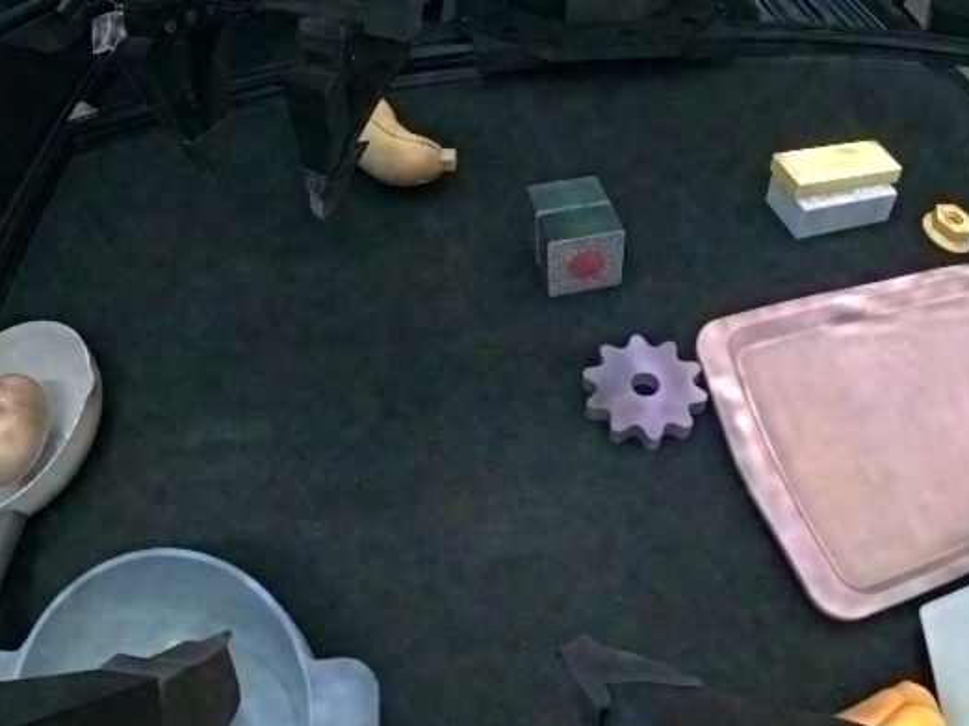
distance camera the toy gear
In inches, please. Roughly is fine. Use a full sentence. The toy gear sits 11 inches from the camera.
Where's the pink rectangular slab at (886, 446) relative to the claw, left or right? Use a full sentence. For alignment with the pink rectangular slab at (886, 446), the direction of travel is right.
What's the along-axis gap between the gripper tips and the pink rectangular slab at (886, 446), in inches? Roughly is fine. Use a full sentence. The pink rectangular slab at (886, 446) lies ahead of the gripper tips, along the gripper axis, by 6 inches.
To grab the toy gear, do I steer left or right? Use a full sentence. Aligning the TCP with the toy gear requires a shift to the right.
Gripper needs to face the green block at (583, 234). What's the shift across and up/down, in inches? Roughly is fine. Use a full sentence. The in-plane displacement between the gripper axis and the green block at (583, 234) amounts to 3 inches right and 3 inches up.
How far away along the pointing direction is the green block at (583, 234) from the gripper fingertips, in inches? Roughly is fine. Use a full sentence. Measured along the approach axis, the fingertips are short of the green block at (583, 234) by 8 inches.
